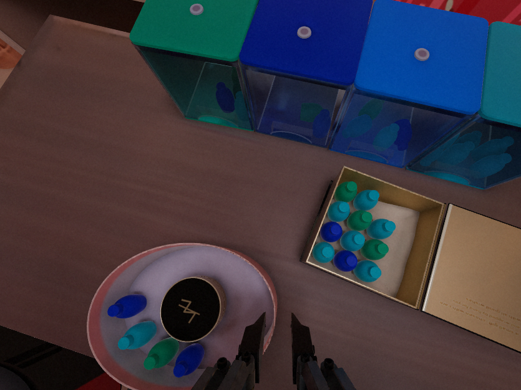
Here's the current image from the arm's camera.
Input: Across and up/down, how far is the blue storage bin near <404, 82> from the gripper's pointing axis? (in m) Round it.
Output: It's 0.12 m right and 0.22 m up.
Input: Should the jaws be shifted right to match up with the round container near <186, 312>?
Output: nope
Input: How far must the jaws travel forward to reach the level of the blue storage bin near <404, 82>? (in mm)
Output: Roughly 25 mm.
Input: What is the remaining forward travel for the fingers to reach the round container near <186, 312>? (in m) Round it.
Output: The round container near <186, 312>: 0.05 m.
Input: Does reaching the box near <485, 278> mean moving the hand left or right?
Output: Right, as far as I can tell.
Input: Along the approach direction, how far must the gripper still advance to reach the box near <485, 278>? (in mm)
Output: The box near <485, 278>: 33 mm.
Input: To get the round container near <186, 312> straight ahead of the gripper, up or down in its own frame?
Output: You'd move down.
